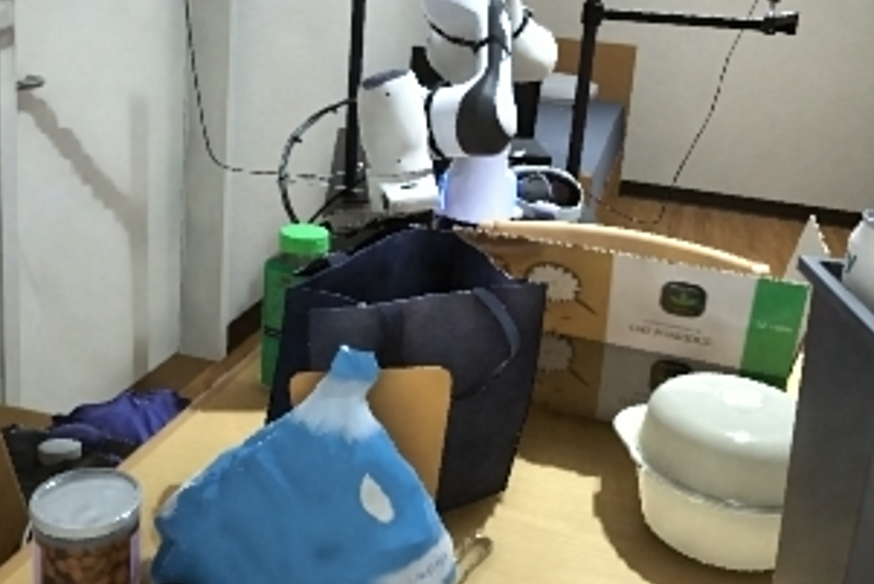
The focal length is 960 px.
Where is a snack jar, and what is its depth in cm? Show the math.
Pixel: (103, 504)
Edges: (32, 553), (138, 553)
Apparent span = 138 − 32 = 106 px
Physical span ≈ 7.8 cm
Distance = focal length × physical span ÷ apparent span = 960 × 7.8 ÷ 106 = 70.6 cm
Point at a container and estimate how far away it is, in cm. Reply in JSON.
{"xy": [736, 527], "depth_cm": 86.5}
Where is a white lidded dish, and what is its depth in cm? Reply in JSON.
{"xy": [715, 425], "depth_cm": 88.2}
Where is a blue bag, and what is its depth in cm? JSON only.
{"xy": [303, 541], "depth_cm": 71.2}
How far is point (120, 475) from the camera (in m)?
0.790
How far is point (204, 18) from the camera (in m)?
2.760
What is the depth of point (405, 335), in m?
0.865
